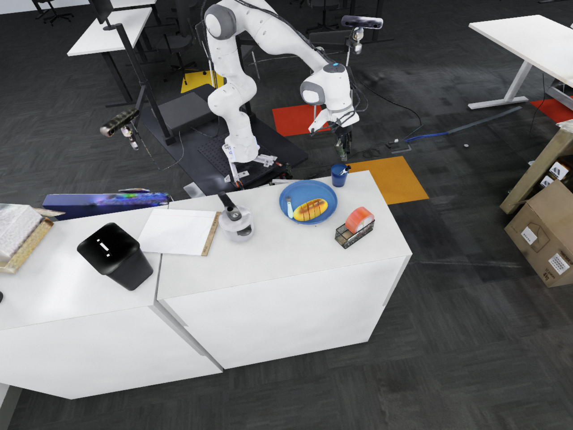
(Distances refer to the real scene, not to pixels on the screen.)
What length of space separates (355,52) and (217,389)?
1.981m

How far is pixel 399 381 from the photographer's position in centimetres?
171.3

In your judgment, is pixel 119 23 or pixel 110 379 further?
pixel 110 379

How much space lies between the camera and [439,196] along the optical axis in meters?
2.605

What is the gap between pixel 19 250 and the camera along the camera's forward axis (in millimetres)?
1116

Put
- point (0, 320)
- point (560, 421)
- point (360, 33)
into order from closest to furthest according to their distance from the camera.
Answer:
point (0, 320)
point (360, 33)
point (560, 421)

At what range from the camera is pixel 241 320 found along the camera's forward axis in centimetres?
126.1

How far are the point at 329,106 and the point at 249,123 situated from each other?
520 millimetres

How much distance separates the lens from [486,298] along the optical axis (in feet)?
6.539

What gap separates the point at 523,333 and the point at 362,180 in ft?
5.124

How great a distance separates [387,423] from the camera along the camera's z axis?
159.0 cm

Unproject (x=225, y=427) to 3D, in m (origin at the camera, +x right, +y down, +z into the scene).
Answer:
(-0.341, 1.188, 1.622)

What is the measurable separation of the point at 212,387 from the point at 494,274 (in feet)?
6.796

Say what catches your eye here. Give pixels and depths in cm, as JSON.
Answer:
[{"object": "bin lid", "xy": [113, 249], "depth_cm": 94.5}, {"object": "black wire mesh holder", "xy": [344, 245], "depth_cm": 107.8}, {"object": "black container", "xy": [131, 277], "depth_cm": 98.9}, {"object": "blue plate", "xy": [309, 190], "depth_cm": 128.5}, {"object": "pot lid", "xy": [236, 218], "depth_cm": 107.4}]

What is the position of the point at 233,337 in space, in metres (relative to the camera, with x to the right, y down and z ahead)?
(-0.257, 0.593, 1.408)

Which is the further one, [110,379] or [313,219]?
[110,379]

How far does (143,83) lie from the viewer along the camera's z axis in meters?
1.498

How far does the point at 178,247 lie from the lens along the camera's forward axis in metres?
1.127
